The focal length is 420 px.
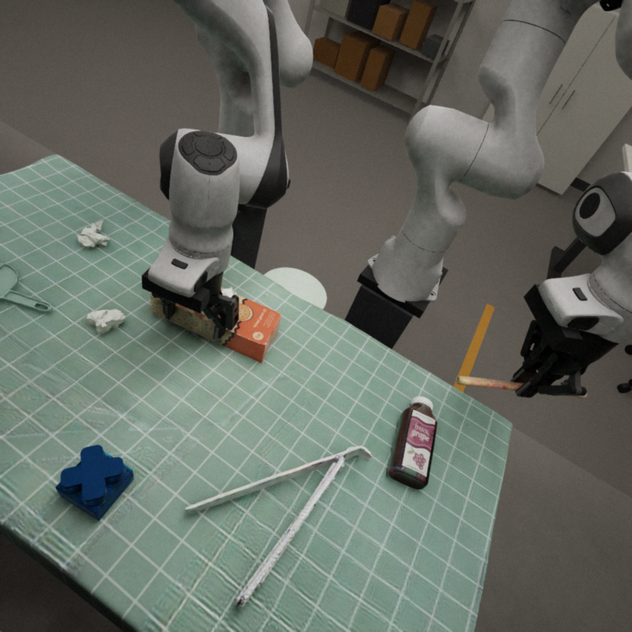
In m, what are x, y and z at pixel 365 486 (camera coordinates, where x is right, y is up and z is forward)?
(0.078, -0.269, 0.662)

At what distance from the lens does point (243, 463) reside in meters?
0.636

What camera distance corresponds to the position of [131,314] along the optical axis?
2.504 feet

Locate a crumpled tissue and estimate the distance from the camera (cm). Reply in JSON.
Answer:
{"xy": [105, 318], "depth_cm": 70.6}

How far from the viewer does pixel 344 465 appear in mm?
650

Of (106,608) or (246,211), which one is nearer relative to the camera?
(106,608)

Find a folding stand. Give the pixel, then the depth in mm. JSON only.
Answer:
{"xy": [318, 492], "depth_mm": 577}

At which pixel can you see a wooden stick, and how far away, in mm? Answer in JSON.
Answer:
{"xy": [479, 383], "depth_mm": 636}

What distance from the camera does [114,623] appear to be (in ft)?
1.786

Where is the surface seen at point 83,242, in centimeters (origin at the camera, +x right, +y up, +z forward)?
(-46.2, 14.5, 82.9)

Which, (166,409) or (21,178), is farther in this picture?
(21,178)

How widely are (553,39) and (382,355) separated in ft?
1.958

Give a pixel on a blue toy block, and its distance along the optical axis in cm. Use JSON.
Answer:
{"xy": [99, 479], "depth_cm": 51.8}

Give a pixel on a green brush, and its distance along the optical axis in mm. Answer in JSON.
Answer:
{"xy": [7, 273], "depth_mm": 744}

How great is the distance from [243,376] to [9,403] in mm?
343

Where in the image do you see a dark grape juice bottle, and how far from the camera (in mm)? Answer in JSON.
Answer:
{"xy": [402, 468], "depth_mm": 657}

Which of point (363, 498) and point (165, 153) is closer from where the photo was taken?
point (165, 153)

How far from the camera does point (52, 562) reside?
501 millimetres

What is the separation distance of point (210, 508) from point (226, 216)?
399 millimetres

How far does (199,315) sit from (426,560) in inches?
20.73

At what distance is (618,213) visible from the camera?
47.5cm

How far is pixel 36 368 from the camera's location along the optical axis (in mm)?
650

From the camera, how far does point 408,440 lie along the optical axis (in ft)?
2.268
